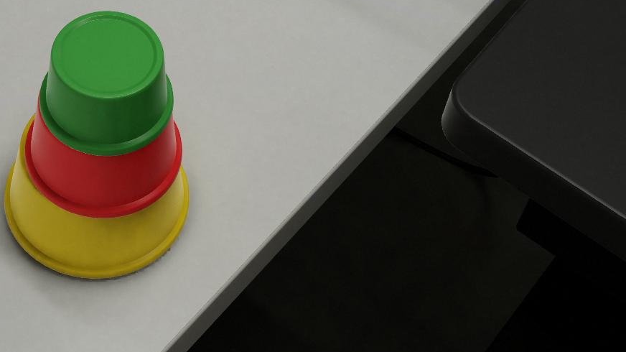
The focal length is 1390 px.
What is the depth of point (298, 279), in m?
1.376
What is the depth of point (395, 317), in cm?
136.1
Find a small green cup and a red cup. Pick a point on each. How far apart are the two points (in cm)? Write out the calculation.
Small green cup: pixel (85, 103), depth ≈ 55.8 cm
Red cup: pixel (159, 160), depth ≈ 60.1 cm
Difference in the image plane ≈ 3.7 cm
Depth difference = 60.1 − 55.8 = 4.3 cm
Distance = √(difference in the image plane² + depth difference²) = √(3.7² + 4.3²) = 5.7 cm
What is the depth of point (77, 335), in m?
0.617
